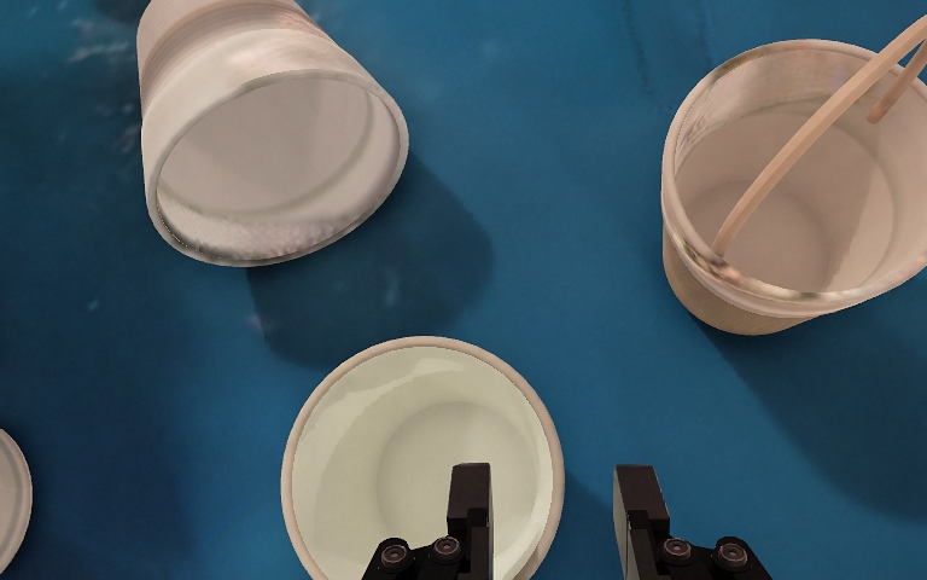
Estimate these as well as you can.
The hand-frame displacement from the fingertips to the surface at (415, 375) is 35 mm left, 4 mm up and 41 mm forward.
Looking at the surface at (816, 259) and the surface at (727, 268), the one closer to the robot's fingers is the surface at (727, 268).
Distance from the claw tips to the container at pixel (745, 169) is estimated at 125 mm.
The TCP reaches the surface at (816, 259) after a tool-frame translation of 84 mm right, 22 mm up and 84 mm forward.
